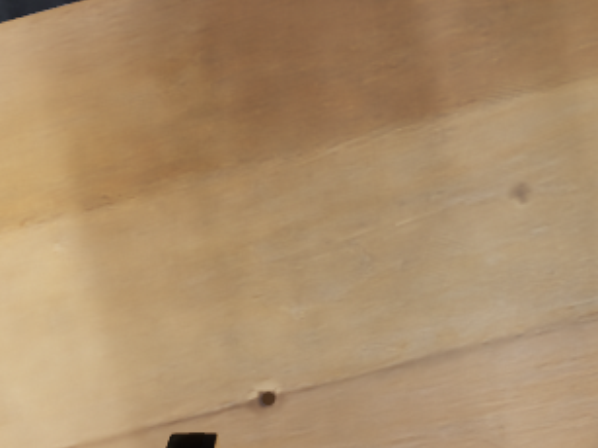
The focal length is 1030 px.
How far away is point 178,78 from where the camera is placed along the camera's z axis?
34.5 cm

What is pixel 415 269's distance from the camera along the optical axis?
1.122 feet

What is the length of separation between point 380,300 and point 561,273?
60 millimetres

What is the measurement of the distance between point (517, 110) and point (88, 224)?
14.7 centimetres

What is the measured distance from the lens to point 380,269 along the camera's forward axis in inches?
13.49

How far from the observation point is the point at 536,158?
0.34m

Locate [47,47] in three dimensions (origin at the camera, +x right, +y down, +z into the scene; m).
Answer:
(-0.083, -0.058, 0.348)

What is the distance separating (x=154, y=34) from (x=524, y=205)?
13.4cm

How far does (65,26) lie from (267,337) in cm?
12.3

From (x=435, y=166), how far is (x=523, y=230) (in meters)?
0.04

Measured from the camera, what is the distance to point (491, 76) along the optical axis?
338 millimetres

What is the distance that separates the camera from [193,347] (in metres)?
0.35

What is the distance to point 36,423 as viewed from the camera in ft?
1.16

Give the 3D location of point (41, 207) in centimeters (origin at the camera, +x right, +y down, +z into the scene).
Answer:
(-8.6, -0.5, 35.0)

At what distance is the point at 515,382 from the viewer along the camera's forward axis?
1.118ft

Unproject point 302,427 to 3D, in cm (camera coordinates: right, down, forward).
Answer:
(0.1, 6.9, 34.7)

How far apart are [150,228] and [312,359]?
0.07 m

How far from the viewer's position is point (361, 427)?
345 millimetres
